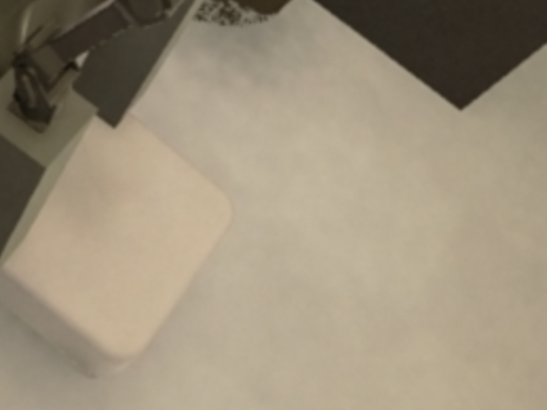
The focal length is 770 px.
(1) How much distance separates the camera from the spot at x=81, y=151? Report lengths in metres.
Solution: 1.7
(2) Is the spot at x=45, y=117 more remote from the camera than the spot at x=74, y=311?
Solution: no
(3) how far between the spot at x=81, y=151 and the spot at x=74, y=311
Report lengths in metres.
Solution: 0.4
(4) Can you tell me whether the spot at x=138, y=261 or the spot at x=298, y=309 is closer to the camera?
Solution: spot at x=138, y=261
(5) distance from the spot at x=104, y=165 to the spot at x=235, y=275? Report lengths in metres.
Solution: 0.5
